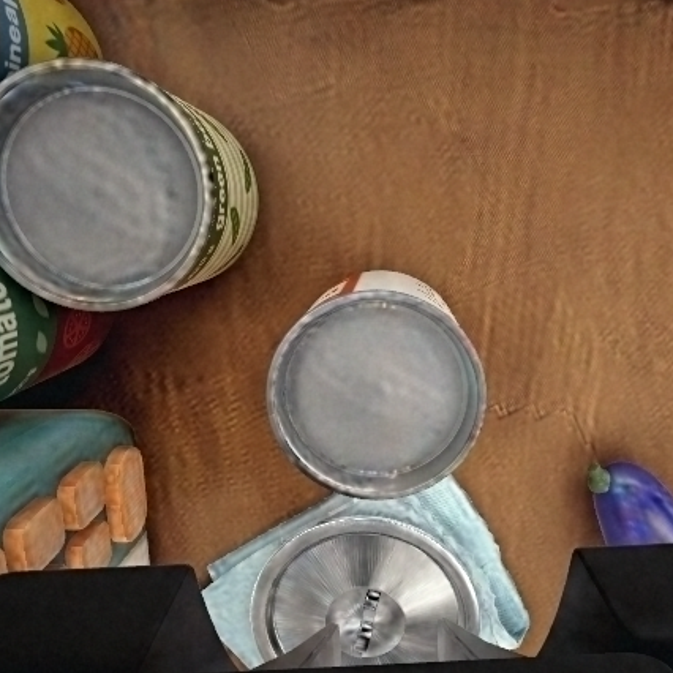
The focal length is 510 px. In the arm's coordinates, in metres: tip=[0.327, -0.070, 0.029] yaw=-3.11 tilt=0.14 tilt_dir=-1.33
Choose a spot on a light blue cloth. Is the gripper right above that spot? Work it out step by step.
Light blue cloth: pixel (466, 539)
Going straight down, the gripper lands at: (389, 494)
Error right in the image ~ 0.032 m
Error up in the image ~ -0.025 m
Image right, in the arm's axes = (cos(yaw), sin(yaw)) = (cos(-3.11), sin(-3.11)) = (-1.000, -0.032)
Image up, in the arm's axes = (-sin(yaw), cos(yaw)) = (0.032, -1.000)
Move = error right * image right + error up * image up = 0.032 * (-1.000, -0.032) + (-0.025) * (0.032, -1.000) = (-0.033, 0.024) m
Goal = tip + move = (0.327, -0.070) + (-0.033, 0.024) = (0.294, -0.046) m
Distance to move = sqrt((-0.033)**2 + 0.024**2) = 0.041 m
Lined up (within 0.02 m)? 0.041 >= 0.02, so no
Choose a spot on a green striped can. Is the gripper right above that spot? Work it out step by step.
Green striped can: pixel (236, 207)
Going straight down, the gripper lands at: (389, 494)
Error right in the image ~ -0.047 m
Error up in the image ~ 0.118 m
Image right, in the arm's axes = (cos(yaw), sin(yaw)) = (cos(-3.11), sin(-3.11)) = (-1.000, -0.032)
Image up, in the arm's axes = (-sin(yaw), cos(yaw)) = (0.032, -1.000)
Move = error right * image right + error up * image up = -0.047 * (-1.000, -0.032) + 0.118 * (0.032, -1.000) = (0.051, -0.116) m
Goal = tip + move = (0.327, -0.070) + (0.051, -0.116) = (0.378, -0.186) m
Distance to move = sqrt(0.051**2 + (-0.116)**2) = 0.127 m
Lined up (within 0.02 m)? 0.127 >= 0.02, so no
